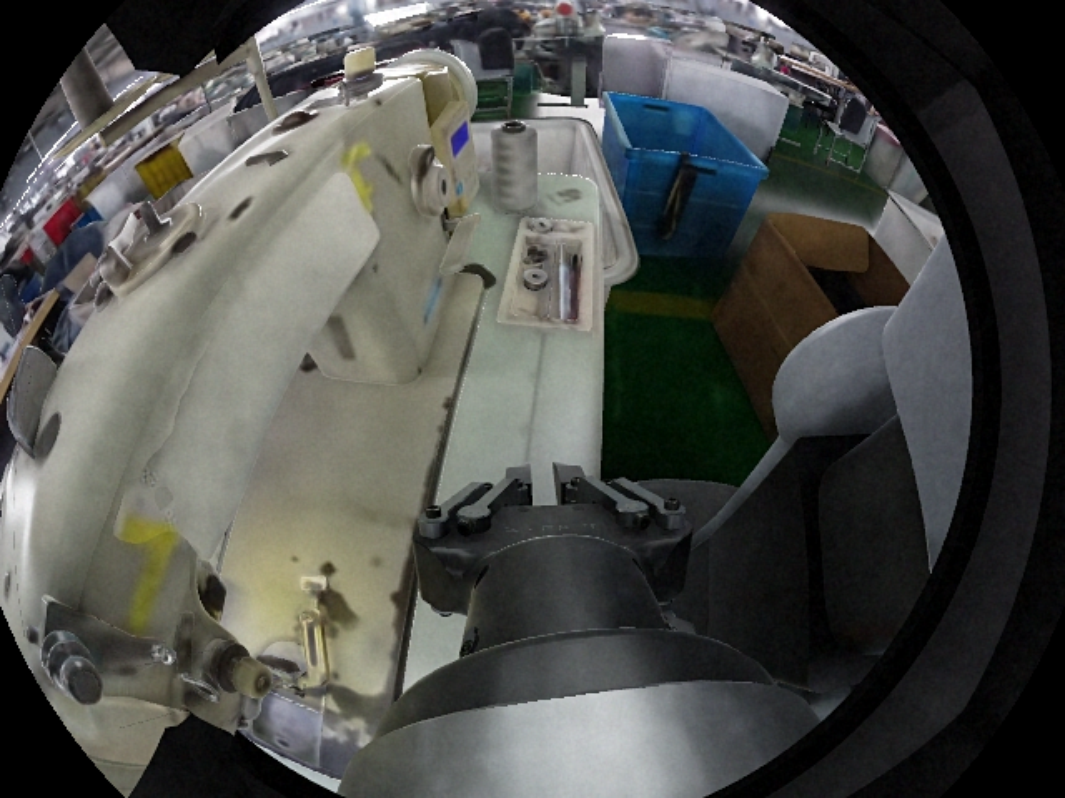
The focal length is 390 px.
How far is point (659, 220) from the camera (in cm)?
138.3
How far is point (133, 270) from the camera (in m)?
0.093
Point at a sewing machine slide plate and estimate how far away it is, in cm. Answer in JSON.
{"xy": [295, 722], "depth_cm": 18.1}
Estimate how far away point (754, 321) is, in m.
1.085
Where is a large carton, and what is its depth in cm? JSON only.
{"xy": [791, 298], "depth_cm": 89.1}
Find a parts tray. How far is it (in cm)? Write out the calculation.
Position in the image: (538, 311)
Edges: (507, 269), (592, 277)
Size in the image = √((592 - 507)² + (277 - 269)²) = 85 px
Physical size ≈ 9.1 cm
Depth = focal length × physical size / size in the image = 390 × 9.1 / 85 = 41.8 cm
